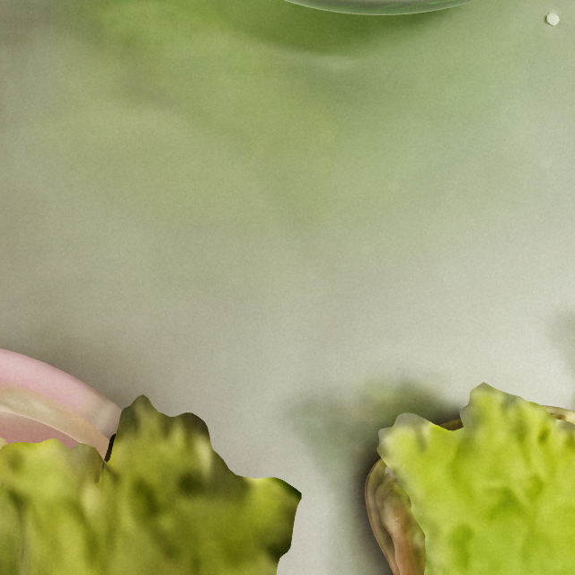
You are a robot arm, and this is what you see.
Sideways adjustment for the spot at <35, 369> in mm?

Left: 62 mm.

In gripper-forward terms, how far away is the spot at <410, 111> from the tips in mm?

206 mm.

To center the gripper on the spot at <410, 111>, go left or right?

Right.

